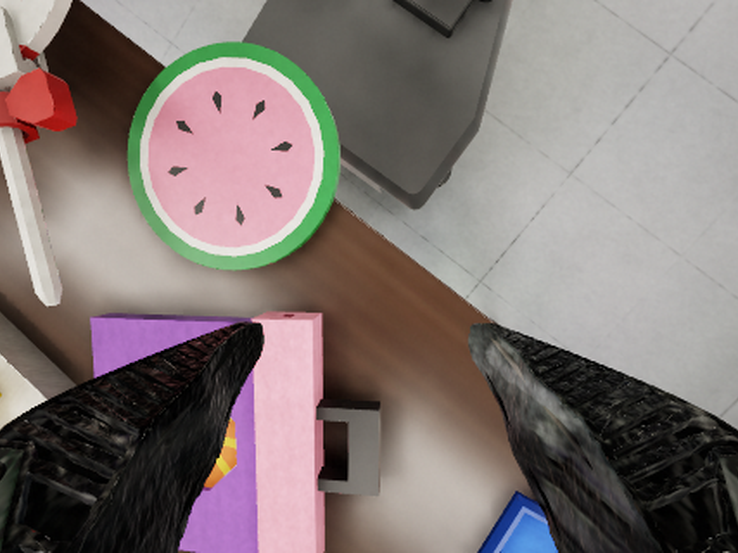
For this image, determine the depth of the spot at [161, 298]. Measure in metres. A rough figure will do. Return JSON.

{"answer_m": 0.23}

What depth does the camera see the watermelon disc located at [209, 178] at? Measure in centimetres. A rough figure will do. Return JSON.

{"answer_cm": 21}

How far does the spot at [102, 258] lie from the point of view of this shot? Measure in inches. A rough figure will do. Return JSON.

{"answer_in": 9}

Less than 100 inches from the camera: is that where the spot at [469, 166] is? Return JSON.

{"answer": true}

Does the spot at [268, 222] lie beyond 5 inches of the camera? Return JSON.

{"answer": true}

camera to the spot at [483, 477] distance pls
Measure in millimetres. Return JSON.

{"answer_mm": 216}

